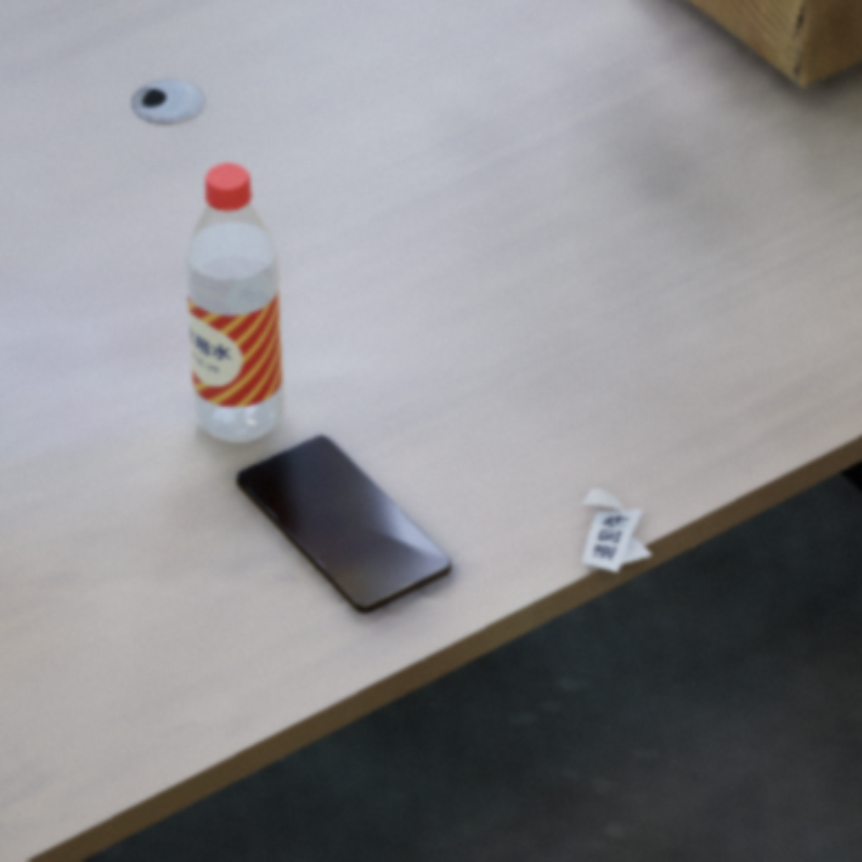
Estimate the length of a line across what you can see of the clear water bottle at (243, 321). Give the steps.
Real size: about 6.2 cm
Opposite edges: (190, 324), (281, 320)
Size in the image = sqrt((281 - 190)^2 + (324 - 320)^2) = 91 px
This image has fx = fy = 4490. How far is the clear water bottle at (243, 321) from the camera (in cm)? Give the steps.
Distance from the camera = focal length * real size / size in the image = 4490 * 6.2 / 91 = 305.9 cm
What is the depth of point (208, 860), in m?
3.829
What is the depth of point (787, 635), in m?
4.063
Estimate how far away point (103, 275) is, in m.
3.274
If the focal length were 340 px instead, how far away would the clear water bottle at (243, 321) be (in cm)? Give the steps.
Distance from the camera = focal length * real size / size in the image = 340 * 6.2 / 91 = 23.2 cm
